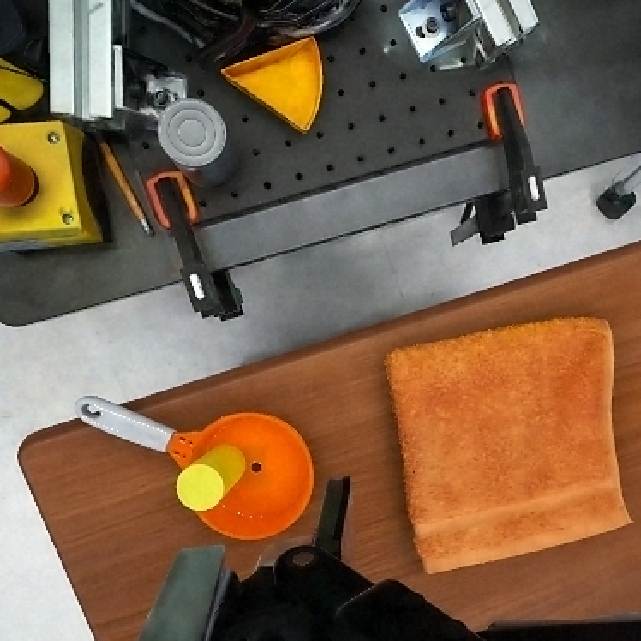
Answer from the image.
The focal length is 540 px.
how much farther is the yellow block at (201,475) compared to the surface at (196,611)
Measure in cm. 25.1
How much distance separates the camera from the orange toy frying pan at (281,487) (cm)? 39.7
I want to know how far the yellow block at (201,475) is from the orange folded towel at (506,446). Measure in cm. 21.5
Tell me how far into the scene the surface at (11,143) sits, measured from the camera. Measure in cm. 38.8
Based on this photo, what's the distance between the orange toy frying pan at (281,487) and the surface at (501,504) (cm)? 16.5
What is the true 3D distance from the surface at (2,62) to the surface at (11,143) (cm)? 8.5
